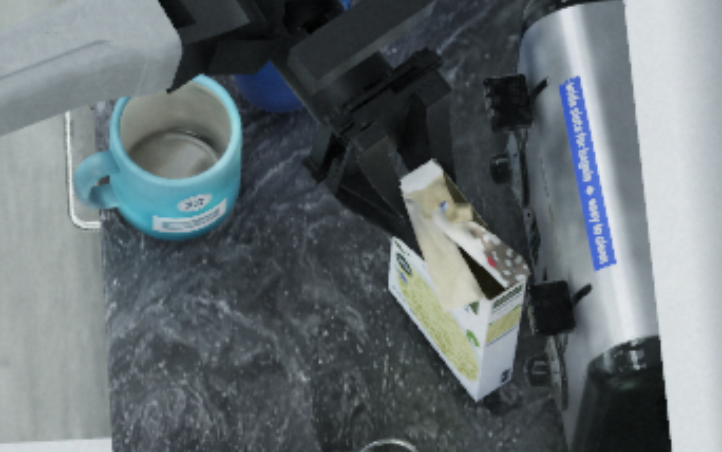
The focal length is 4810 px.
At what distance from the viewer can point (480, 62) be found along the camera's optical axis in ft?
10.27

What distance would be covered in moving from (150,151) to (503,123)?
0.27 metres

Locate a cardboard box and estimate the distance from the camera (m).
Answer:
(484, 326), 2.905 m

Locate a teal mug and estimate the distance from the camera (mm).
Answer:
(191, 170), 3083 mm

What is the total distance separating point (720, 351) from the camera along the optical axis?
2.33 metres

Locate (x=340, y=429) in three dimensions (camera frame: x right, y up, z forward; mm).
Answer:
(-13, -128, 3022)

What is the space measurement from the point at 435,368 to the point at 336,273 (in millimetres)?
90

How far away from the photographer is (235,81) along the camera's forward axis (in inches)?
122.13

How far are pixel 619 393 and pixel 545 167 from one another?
15.5cm

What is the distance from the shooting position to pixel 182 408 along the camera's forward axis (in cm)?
302.3

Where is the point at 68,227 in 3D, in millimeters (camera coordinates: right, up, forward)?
(-244, -1, 4017)

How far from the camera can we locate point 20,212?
402.1cm

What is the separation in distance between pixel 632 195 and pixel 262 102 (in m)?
0.31

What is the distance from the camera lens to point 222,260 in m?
3.07

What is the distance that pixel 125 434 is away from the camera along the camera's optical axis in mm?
3015

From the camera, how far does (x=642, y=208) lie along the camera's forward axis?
288.6 cm
